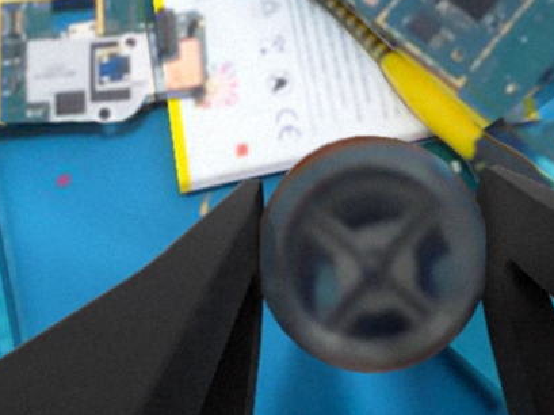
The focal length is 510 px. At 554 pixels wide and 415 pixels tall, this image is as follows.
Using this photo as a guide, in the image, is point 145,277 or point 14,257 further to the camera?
point 14,257

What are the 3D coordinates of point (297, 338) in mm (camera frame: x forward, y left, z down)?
(80, -3, 20)

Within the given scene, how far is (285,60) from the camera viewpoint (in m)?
0.132

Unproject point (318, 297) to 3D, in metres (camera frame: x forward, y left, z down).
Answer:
(0.078, -0.007, 0.013)

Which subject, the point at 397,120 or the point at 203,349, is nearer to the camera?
the point at 203,349

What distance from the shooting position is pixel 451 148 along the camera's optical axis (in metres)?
0.128

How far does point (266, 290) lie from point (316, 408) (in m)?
0.067

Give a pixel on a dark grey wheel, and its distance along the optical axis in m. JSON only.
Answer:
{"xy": [359, 285], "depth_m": 0.077}

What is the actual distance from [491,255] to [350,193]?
0.074ft

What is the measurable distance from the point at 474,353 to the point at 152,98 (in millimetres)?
106

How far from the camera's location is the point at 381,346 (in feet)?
0.258

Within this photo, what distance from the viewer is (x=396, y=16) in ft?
0.382

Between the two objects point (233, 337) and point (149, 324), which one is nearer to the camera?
point (149, 324)

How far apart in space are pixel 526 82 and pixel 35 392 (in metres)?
0.116

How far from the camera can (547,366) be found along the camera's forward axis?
0.064 metres

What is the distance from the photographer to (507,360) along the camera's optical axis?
7.0cm

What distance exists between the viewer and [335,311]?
0.078m

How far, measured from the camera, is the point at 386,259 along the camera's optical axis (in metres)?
0.077
